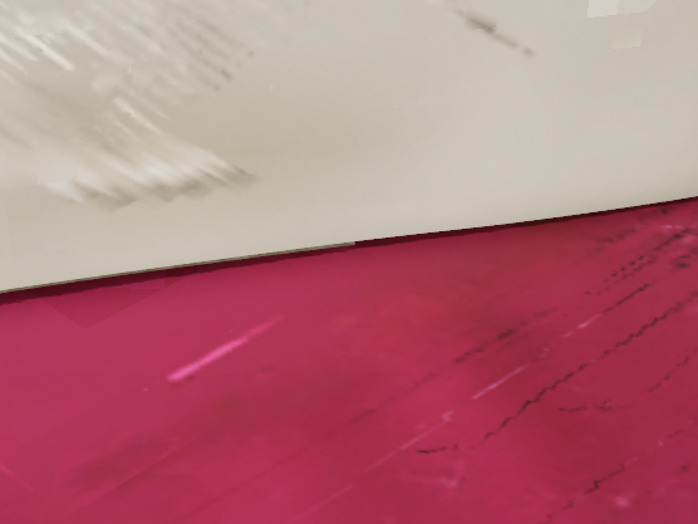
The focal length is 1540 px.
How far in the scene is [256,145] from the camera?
23.7 centimetres

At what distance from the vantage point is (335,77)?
9.23 inches

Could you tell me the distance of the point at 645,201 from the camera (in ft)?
0.88

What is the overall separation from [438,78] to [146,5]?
0.161ft

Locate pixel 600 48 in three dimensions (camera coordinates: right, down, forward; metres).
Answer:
(0.040, -0.034, 0.247)

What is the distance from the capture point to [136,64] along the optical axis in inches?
8.76

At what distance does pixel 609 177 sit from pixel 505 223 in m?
0.02

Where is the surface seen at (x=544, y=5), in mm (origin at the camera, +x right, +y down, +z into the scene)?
(30, -40, 239)

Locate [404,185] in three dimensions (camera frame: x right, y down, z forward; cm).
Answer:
(0.9, -1.2, 25.0)

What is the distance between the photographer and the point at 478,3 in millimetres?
235

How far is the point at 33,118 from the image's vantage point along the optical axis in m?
0.22

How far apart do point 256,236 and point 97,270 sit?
0.03 meters

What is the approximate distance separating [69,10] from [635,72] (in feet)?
0.31

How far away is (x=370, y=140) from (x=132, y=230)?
40 mm

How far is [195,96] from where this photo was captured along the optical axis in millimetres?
229

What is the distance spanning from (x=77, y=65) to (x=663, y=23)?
9.4cm

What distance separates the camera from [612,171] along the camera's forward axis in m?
0.26

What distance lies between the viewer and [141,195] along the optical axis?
23.6 cm
